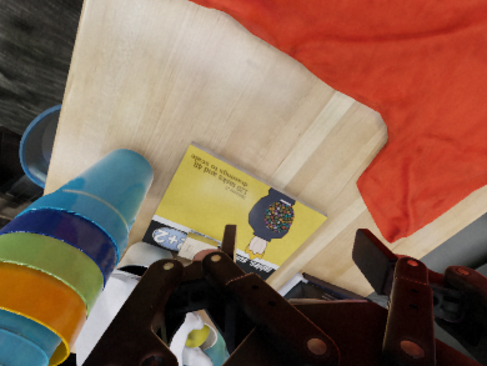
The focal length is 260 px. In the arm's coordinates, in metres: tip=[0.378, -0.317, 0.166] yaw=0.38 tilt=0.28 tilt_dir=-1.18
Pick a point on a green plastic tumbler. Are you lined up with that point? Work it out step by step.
Green plastic tumbler: pixel (73, 270)
Going straight down, the gripper lands at: (272, 129)
Error right in the picture ≈ -0.153 m
Error up in the picture ≈ -0.043 m
Picture right, in the arm's axes = (cos(yaw), sin(yaw)) = (cos(0.38), sin(0.38)) = (0.929, 0.371)
Picture up, in the arm's axes = (-sin(yaw), cos(yaw)) = (-0.371, 0.929)
Move = error right * picture right + error up * picture up = -0.153 * (0.929, 0.371) + (-0.043) * (-0.371, 0.929) = (-0.126, -0.097) m
Goal = tip + move = (0.378, -0.317) + (-0.126, -0.097) = (0.252, -0.414) m
Length of the move = sqrt((-0.126)^2 + (-0.097)^2) = 0.159 m
Lined up (within 0.02 m)? 0.159 >= 0.02, so no
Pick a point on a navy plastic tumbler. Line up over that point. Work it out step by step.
Navy plastic tumbler: pixel (50, 217)
Going straight down, the gripper lands at: (272, 129)
Error right in the picture ≈ -0.182 m
Error up in the picture ≈ -0.023 m
Picture right, in the arm's axes = (cos(yaw), sin(yaw)) = (cos(0.38), sin(0.38)) = (0.929, 0.371)
Picture up, in the arm's axes = (-sin(yaw), cos(yaw)) = (-0.371, 0.929)
Move = error right * picture right + error up * picture up = -0.182 * (0.929, 0.371) + (-0.023) * (-0.371, 0.929) = (-0.161, -0.089) m
Goal = tip + move = (0.378, -0.317) + (-0.161, -0.089) = (0.217, -0.406) m
Length of the move = sqrt((-0.161)^2 + (-0.089)^2) = 0.184 m
Lined up before the move (within 0.02 m)? 0.184 >= 0.02, so no
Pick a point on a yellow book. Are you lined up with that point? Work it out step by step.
Yellow book: pixel (202, 195)
Going straight down, the gripper lands at: (272, 129)
Error right in the picture ≈ -0.091 m
Error up in the picture ≈ -0.095 m
Picture right, in the arm's axes = (cos(yaw), sin(yaw)) = (cos(0.38), sin(0.38)) = (0.929, 0.371)
Picture up, in the arm's axes = (-sin(yaw), cos(yaw)) = (-0.371, 0.929)
Move = error right * picture right + error up * picture up = -0.091 * (0.929, 0.371) + (-0.095) * (-0.371, 0.929) = (-0.049, -0.122) m
Goal = tip + move = (0.378, -0.317) + (-0.049, -0.122) = (0.329, -0.439) m
Length of the move = sqrt((-0.049)^2 + (-0.122)^2) = 0.131 m
Lined up (within 0.02 m)? 0.131 >= 0.02, so no
